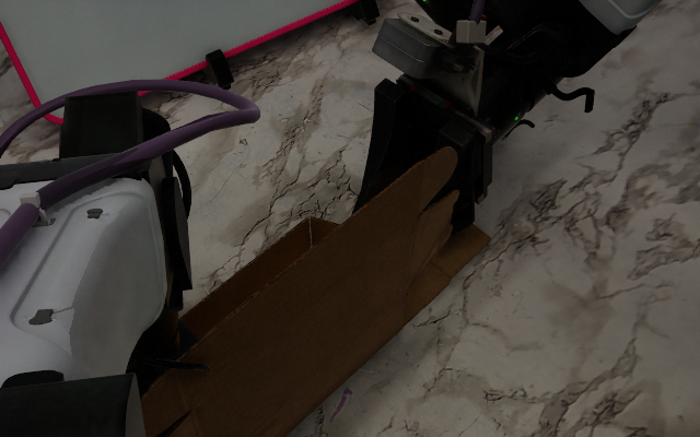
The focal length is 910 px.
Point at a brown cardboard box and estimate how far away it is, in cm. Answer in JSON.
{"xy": [269, 322], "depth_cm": 47.6}
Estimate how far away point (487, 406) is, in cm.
62.4
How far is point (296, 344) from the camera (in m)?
0.520
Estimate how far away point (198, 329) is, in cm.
62.7
